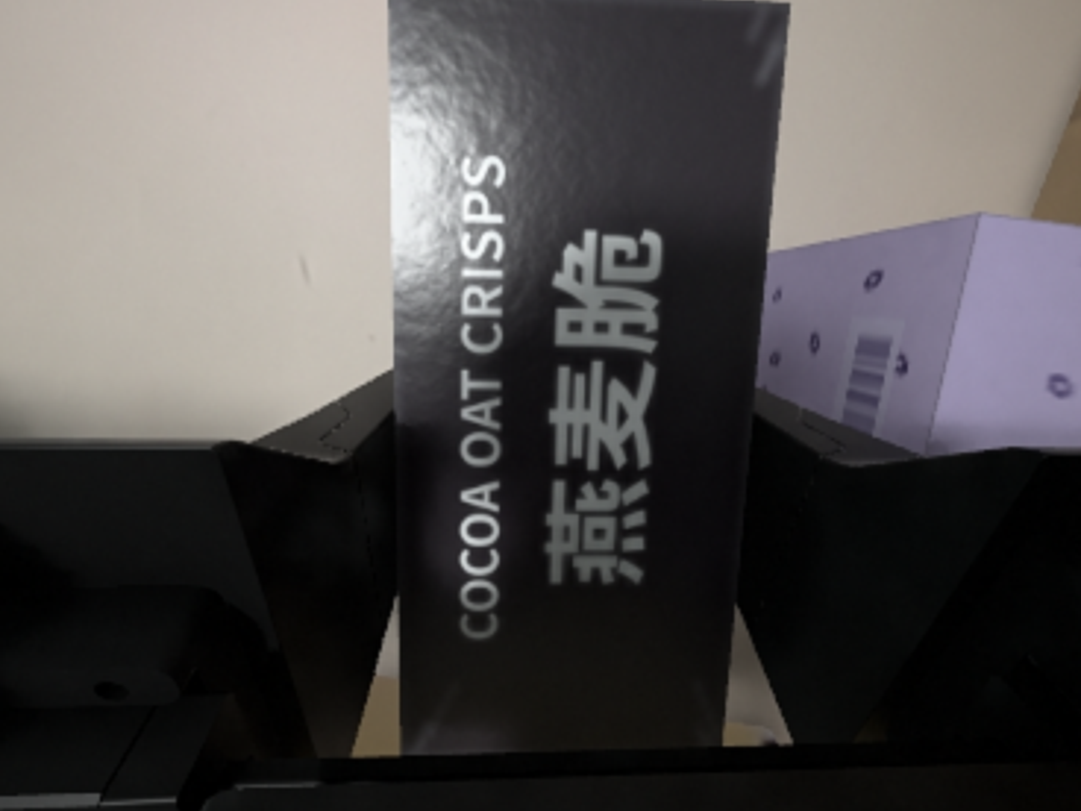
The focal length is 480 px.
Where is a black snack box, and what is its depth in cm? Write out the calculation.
Location: (521, 451)
Endpoints: (393, 367), (757, 367)
Size in pixels = 757 - 393 = 364 px
Physical size ≈ 5.6 cm
Distance from the camera = focal length * physical size / size in pixels = 480 * 5.6 / 364 = 7.4 cm
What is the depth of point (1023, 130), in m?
0.229
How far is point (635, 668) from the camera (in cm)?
8.1
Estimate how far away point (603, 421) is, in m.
0.075
